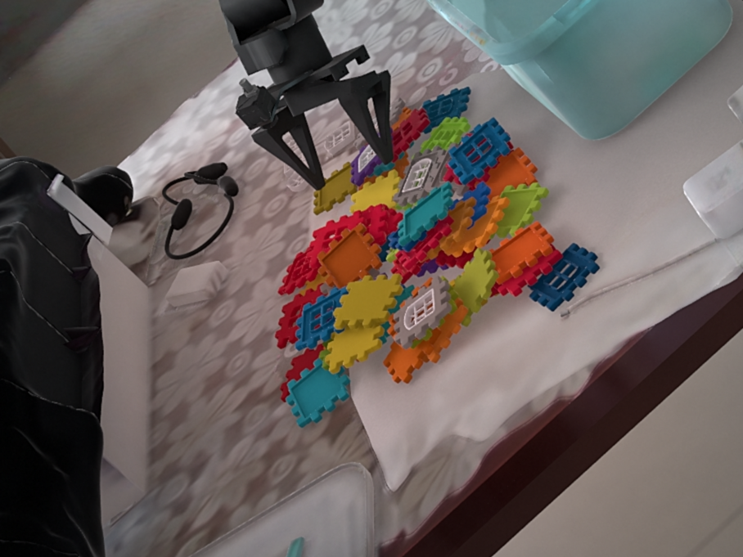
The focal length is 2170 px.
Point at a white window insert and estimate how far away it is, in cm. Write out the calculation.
Location: (330, 139)
Edge pixels: (325, 148), (354, 128)
Size in the image = √((354 - 325)² + (148 - 128)²) = 35 px
Physical size ≈ 3.4 cm
Depth = focal length × physical size / size in the image = 2170 × 3.4 / 35 = 210.8 cm
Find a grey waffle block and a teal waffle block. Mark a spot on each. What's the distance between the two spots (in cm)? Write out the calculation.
Grey waffle block: at (429, 158), depth ≈ 190.0 cm
Teal waffle block: at (425, 220), depth ≈ 177.3 cm
Difference in the image plane ≈ 6.0 cm
Depth difference = 190.0 - 177.3 = 12.7 cm
Total distance = √(difference in the image plane² + depth difference²) = √(6.0² + 12.7²) = 14.0 cm
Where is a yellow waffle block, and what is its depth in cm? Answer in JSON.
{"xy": [363, 305], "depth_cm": 176.0}
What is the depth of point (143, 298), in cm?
212.3
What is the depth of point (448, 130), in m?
1.919
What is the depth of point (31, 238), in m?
1.969
